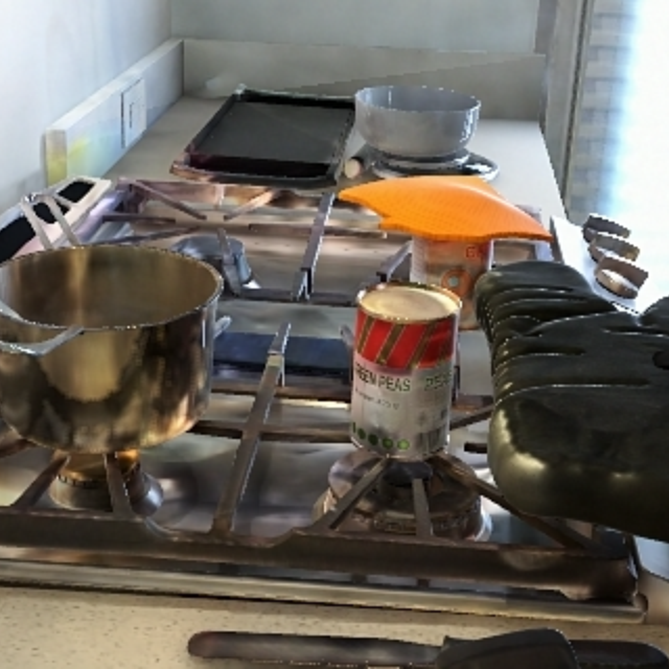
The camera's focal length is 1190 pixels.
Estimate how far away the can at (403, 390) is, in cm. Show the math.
Real size: about 13.1 cm
Edges: (400, 461), (409, 282)
Size in pixels = sqrt((409 - 400)^2 + (461 - 282)^2) = 179 px
Depth = focal length * real size / size in pixels = 1190 * 13.1 / 179 = 87.1 cm
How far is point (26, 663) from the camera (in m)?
0.70
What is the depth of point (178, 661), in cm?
71.0
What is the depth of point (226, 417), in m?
1.05
